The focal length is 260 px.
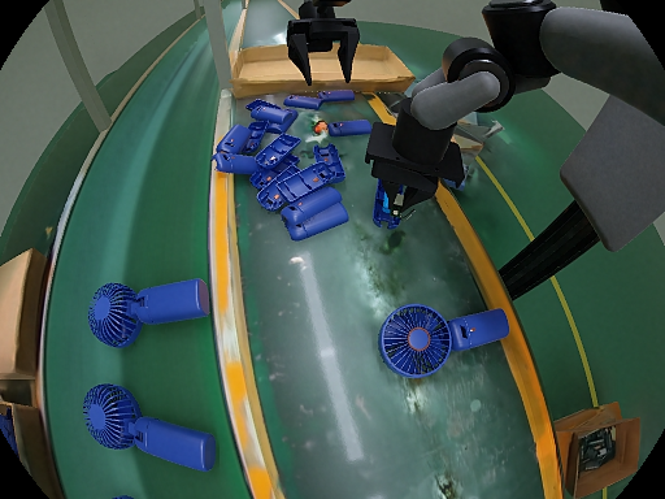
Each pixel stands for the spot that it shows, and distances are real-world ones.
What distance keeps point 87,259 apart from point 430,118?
52.1cm

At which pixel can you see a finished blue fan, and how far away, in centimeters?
(155, 432), 17.3 centimeters

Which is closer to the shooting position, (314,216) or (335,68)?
(314,216)

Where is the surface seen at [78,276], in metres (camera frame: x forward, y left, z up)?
(0.285, 0.423, -0.044)

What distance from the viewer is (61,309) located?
0.253m

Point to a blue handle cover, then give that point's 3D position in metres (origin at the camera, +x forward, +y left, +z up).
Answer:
(324,176), at (0.412, 0.014, 0.119)

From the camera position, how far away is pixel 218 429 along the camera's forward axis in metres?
0.217

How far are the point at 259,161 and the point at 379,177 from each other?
0.828 feet

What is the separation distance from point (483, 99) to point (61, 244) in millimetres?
666

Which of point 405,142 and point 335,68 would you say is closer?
point 405,142

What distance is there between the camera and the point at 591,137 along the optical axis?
0.215 metres

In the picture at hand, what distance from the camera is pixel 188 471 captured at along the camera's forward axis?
0.186 m

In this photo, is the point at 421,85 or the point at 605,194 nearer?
the point at 421,85

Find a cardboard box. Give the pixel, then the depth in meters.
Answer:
(561, 433), 0.473 meters

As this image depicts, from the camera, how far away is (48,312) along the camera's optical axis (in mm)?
246

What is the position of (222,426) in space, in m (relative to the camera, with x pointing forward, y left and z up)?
(0.219, 0.119, -0.193)

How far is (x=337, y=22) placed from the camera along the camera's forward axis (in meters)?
0.277

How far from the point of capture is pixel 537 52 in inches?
4.08

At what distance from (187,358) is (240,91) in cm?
62.4

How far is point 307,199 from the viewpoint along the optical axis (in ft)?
1.237
